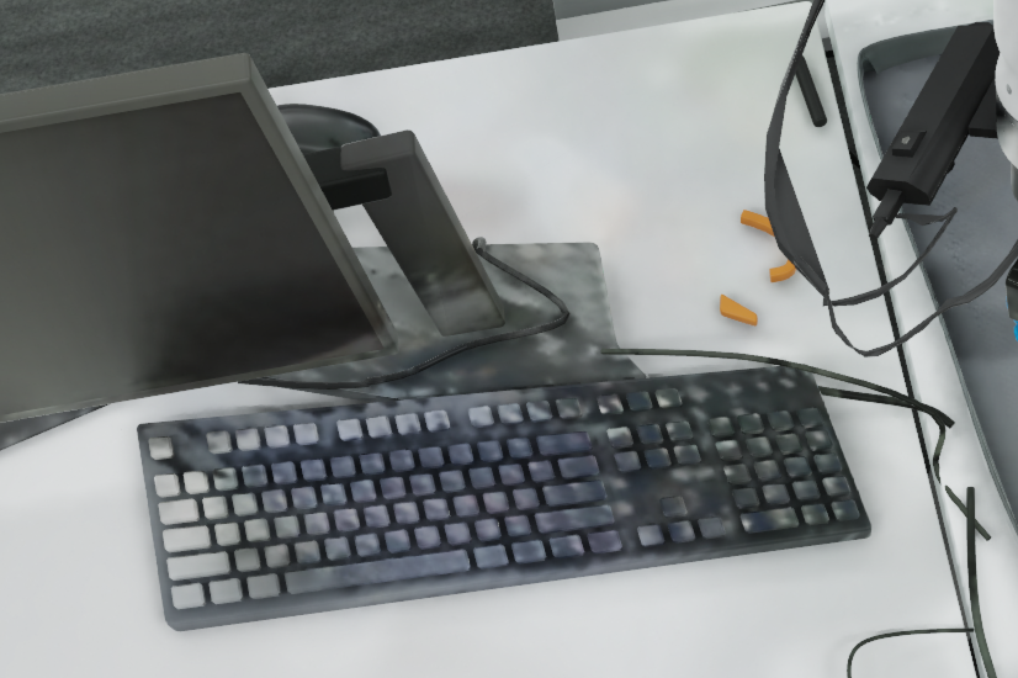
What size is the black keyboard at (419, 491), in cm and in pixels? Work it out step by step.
Actual span ~ 49.3 cm
Opposite edges: (151, 528), (836, 435)
Span in the image = sqrt((836 - 151)**2 + (528 - 435)**2) = 691 px
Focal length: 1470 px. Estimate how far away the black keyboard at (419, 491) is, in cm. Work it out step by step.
Distance from the camera = focal length * actual span / span in the image = 1470 * 49.3 / 691 = 104.9 cm
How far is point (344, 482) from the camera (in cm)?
105.2
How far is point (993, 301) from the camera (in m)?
1.107
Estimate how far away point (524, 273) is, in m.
1.128
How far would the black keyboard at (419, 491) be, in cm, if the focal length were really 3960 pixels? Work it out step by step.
Distance from the camera = focal length * actual span / span in the image = 3960 * 49.3 / 691 = 282.5 cm
